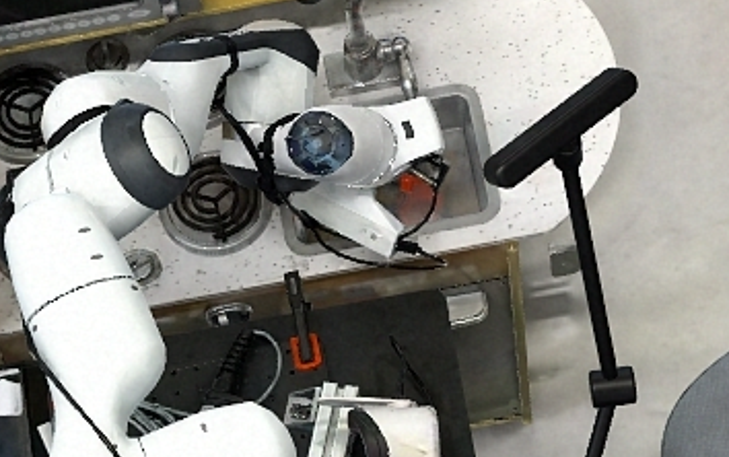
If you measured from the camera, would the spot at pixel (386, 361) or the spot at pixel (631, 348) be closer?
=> The spot at pixel (386, 361)
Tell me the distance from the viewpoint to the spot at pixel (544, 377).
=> Approx. 3.77 m
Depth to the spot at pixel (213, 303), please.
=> Approx. 3.27 m
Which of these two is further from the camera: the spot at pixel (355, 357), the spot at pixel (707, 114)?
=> The spot at pixel (707, 114)
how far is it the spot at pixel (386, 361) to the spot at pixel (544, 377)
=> Approx. 0.77 m
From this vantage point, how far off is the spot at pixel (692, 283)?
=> Approx. 3.81 m
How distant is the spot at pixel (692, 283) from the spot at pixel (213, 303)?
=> Approx. 0.82 m
